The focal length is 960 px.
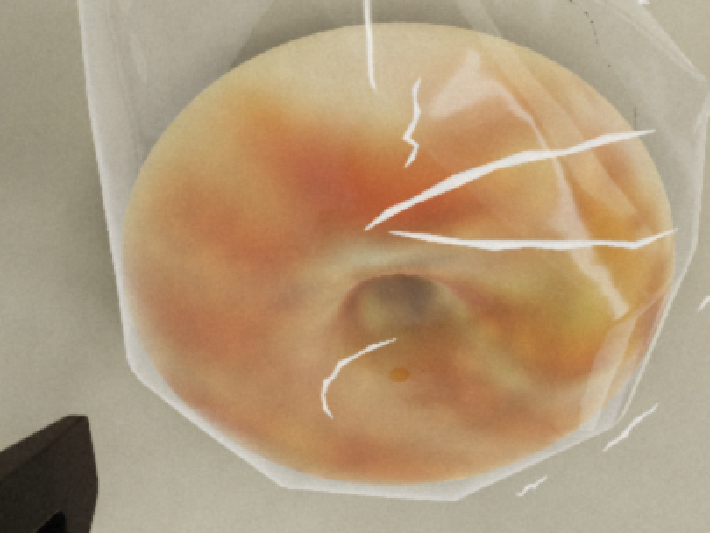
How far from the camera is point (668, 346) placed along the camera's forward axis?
0.670 feet

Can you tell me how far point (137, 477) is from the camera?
0.773ft

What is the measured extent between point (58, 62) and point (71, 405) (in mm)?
88

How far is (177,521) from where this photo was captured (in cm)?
24.7

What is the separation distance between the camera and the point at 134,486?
9.36 inches

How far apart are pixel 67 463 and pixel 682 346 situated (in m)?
0.131

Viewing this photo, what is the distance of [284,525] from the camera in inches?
9.75

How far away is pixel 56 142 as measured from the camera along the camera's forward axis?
0.173 meters

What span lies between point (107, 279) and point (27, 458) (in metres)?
0.078

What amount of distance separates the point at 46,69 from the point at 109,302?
5.3cm

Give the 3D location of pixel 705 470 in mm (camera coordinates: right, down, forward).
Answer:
(85, 49, 231)

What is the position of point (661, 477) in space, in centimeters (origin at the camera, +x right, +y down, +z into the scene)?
(7.4, 5.1, 23.3)

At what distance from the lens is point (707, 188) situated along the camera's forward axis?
177 millimetres

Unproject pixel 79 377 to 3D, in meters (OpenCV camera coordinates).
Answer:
(-0.060, 0.024, 0.213)

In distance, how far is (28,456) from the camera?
0.120 metres

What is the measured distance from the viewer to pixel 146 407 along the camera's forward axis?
21.9 cm

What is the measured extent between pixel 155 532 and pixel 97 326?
73mm
